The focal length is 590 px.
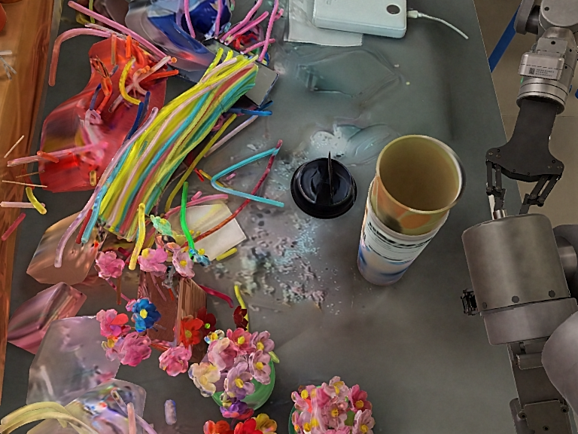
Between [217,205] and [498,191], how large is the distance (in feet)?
1.156

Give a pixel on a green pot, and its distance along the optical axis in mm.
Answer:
[251,365], 575 mm

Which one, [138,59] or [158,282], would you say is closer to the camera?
[158,282]

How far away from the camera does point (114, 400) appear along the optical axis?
22.32 inches

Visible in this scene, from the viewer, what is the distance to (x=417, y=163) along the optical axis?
23.99 inches

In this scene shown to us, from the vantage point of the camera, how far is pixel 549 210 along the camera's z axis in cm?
165.8

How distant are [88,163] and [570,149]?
4.949ft

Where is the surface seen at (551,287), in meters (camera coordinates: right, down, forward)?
(0.159, 0.043, 0.361)

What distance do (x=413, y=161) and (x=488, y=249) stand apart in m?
0.246

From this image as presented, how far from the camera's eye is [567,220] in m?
1.648

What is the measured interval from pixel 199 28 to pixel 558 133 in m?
1.302

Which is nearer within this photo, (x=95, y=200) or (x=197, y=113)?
(x=95, y=200)

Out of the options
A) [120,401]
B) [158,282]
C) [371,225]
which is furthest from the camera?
[158,282]

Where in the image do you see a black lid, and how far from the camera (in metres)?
(320, 192), 0.772 metres

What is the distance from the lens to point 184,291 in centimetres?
64.8

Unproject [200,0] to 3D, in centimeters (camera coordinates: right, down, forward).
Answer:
(-12.9, -31.5, 86.3)

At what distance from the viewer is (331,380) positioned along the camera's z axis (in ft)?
1.913

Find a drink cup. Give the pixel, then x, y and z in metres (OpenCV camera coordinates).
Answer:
[384, 269], at (0.110, 0.060, 0.683)

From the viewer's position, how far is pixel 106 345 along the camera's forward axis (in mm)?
570

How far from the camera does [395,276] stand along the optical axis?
2.334 ft

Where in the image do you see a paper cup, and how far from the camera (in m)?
(430,190), 0.625 m
